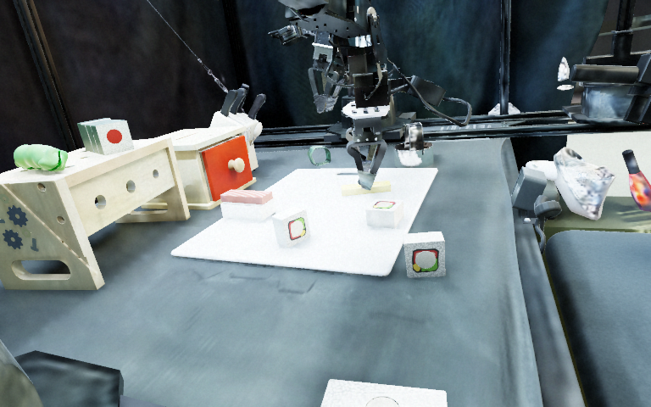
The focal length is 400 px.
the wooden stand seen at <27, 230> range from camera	42.0 centimeters
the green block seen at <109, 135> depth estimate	48.8 centimeters
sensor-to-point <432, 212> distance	52.4 centimeters
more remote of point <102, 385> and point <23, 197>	point <23, 197>
